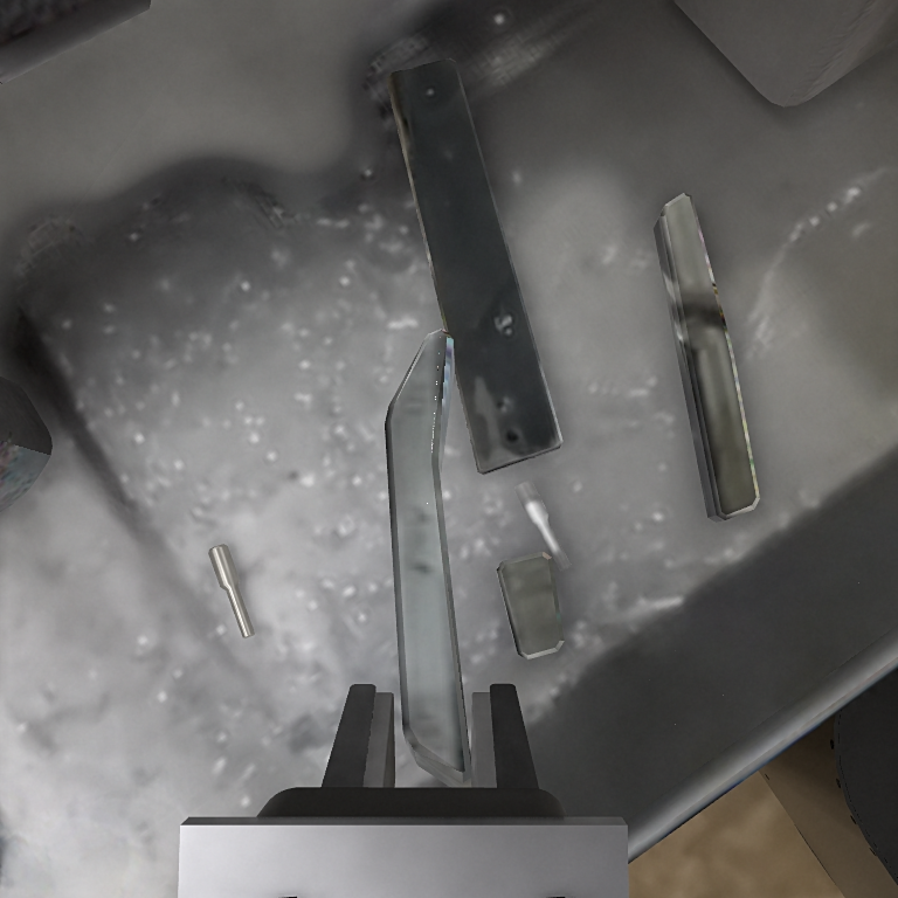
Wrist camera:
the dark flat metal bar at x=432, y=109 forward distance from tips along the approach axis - 0.181 m.
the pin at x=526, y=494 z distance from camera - 0.295 m.
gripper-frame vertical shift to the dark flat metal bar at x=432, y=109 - 0.107 m up.
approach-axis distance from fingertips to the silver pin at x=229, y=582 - 0.123 m.
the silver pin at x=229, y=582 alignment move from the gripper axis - 0.063 m to the left and 0.029 m down.
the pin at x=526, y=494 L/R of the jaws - Right.
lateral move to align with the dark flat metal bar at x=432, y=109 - 0.003 m to the left.
